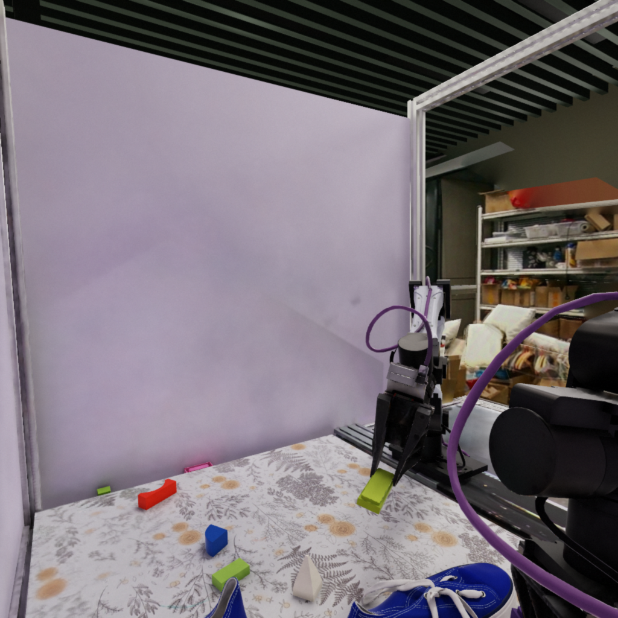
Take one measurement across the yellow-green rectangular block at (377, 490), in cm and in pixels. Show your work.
Actual size: about 3.3 cm
Edges: (366, 484), (387, 495)
Size in the image = sqrt((387 - 366)^2 + (495 - 484)^2) = 24 px
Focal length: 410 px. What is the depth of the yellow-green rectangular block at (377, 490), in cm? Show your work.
Depth = focal length * actual size / size in the image = 410 * 3.3 / 24 = 56.4 cm
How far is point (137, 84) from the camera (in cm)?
87.3
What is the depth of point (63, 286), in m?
0.823
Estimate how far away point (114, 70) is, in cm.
85.0
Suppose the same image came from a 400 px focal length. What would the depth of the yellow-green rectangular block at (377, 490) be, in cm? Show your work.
Depth = focal length * actual size / size in the image = 400 * 3.3 / 24 = 55.0 cm
